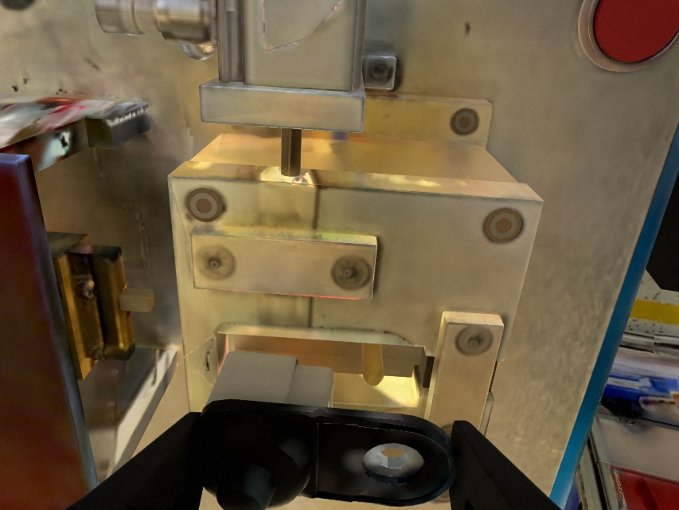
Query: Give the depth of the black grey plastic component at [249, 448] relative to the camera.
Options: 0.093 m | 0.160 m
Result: 0.093 m
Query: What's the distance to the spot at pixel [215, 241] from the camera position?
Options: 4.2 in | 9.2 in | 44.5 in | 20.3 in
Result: 4.2 in
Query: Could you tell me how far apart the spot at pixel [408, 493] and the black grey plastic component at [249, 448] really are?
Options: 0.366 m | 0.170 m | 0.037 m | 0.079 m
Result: 0.037 m
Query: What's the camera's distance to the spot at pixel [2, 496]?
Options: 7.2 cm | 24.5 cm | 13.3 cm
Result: 13.3 cm
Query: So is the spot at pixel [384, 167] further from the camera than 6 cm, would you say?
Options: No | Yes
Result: Yes
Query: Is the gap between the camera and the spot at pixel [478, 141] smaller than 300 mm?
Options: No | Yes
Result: Yes
